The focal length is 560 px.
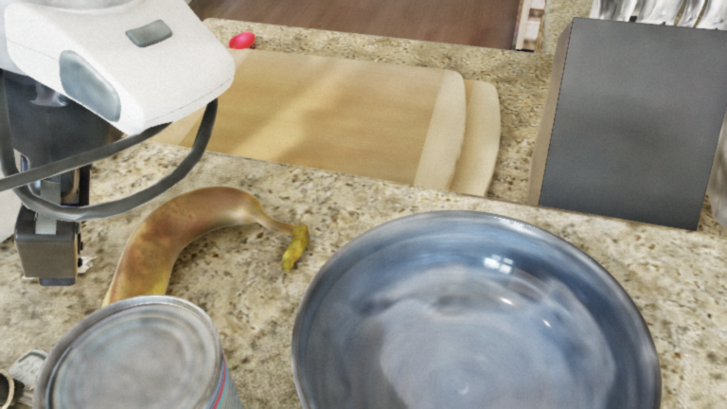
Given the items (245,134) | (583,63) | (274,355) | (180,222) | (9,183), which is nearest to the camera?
(9,183)

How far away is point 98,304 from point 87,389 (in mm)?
182

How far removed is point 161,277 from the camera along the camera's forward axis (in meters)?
0.38

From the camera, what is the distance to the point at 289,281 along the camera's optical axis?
406 millimetres

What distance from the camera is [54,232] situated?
29.0cm

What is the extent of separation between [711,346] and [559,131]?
207 mm

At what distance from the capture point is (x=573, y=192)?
0.49 m

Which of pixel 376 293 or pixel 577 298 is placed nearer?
pixel 577 298

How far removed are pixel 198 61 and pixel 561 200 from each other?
353mm

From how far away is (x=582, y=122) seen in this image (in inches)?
18.96

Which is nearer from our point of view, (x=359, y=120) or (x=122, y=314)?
(x=122, y=314)

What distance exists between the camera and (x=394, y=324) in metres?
0.37

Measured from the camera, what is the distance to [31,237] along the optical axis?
285 millimetres

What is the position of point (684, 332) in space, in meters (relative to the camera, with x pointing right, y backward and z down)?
(0.211, -0.368, 0.084)

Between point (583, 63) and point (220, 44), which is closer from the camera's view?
point (220, 44)

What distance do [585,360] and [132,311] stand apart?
9.91 inches

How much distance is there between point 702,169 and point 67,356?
477mm

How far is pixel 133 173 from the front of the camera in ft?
1.63

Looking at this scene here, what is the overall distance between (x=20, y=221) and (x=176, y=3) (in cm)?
13.6

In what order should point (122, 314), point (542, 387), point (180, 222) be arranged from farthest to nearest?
1. point (180, 222)
2. point (542, 387)
3. point (122, 314)

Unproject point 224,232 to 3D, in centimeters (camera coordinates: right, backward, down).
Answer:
(-11.0, -44.3, 2.2)

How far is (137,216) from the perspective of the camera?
1.503 ft

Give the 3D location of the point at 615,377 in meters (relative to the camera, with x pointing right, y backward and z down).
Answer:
(0.139, -0.309, 0.095)
